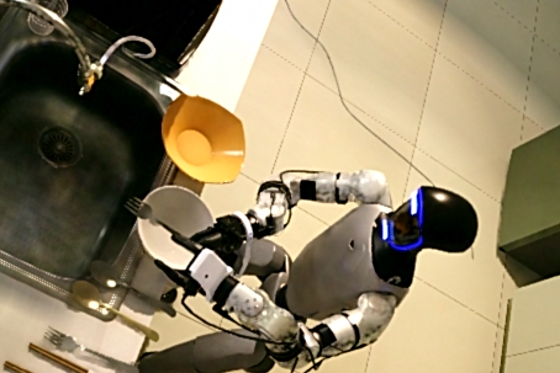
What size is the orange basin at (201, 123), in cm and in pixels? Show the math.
Real span ≈ 19.5 cm
Opposite edges: (163, 119), (244, 160)
Apparent span = √((244 - 163)² + (160 - 119)²) = 91 px
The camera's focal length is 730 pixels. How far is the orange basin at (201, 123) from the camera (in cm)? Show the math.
Distance = focal length × real span / apparent span = 730 × 19.5 / 91 = 156.4 cm
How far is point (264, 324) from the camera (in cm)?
112.4
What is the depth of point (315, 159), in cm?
286.7
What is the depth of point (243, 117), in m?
2.75
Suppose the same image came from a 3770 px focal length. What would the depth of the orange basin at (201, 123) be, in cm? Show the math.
Distance = focal length × real span / apparent span = 3770 × 19.5 / 91 = 807.9 cm
